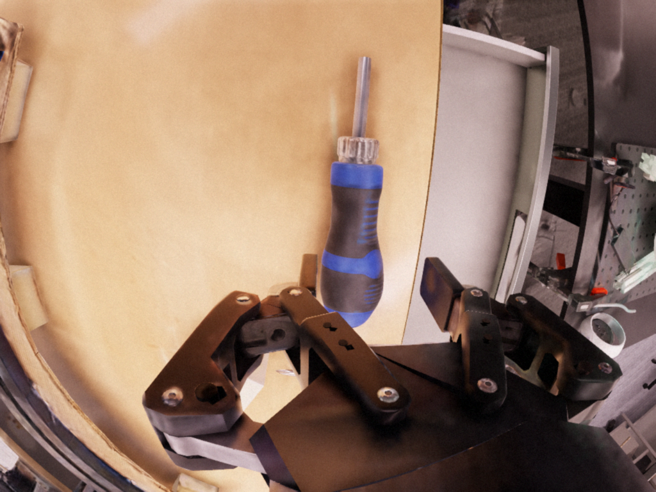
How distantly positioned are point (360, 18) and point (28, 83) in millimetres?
276

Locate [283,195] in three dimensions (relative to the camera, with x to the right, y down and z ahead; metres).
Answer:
(-0.030, -0.034, 0.219)

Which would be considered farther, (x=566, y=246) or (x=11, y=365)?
(x=566, y=246)

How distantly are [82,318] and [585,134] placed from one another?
1.670m

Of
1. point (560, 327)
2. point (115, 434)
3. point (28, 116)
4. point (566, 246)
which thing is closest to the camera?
point (560, 327)

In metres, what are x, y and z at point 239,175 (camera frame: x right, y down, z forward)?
(-0.060, -0.048, 0.213)

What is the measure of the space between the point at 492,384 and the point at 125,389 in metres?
0.359

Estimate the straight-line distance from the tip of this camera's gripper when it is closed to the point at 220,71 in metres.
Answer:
0.160

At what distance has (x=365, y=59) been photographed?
0.571 feet

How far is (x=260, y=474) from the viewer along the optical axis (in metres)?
0.342

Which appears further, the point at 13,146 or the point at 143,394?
the point at 13,146

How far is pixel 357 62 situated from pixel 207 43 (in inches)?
3.99

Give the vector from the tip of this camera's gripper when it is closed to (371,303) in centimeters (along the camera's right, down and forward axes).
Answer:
(0.7, 2.5, 4.7)

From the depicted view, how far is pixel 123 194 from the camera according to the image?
0.211m

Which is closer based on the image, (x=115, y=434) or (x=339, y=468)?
(x=339, y=468)

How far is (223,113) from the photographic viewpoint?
197 millimetres

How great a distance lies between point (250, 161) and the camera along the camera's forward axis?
0.687 feet

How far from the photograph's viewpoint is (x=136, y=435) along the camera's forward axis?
1.032 ft

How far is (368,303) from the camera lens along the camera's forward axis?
0.697 feet

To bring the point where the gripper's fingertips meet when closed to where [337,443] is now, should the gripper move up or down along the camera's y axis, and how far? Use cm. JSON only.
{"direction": "down", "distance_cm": 2.8}

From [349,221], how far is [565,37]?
1466 millimetres

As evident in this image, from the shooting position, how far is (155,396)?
0.064m

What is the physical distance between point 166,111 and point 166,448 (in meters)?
0.205

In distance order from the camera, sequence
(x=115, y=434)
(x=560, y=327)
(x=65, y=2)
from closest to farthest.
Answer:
(x=560, y=327) → (x=65, y=2) → (x=115, y=434)

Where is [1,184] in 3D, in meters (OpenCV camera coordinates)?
(-0.314, -0.059, 0.196)

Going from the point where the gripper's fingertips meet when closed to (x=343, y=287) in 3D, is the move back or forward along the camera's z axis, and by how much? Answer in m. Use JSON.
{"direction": "forward", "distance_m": 0.040}

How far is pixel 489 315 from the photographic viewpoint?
0.318ft
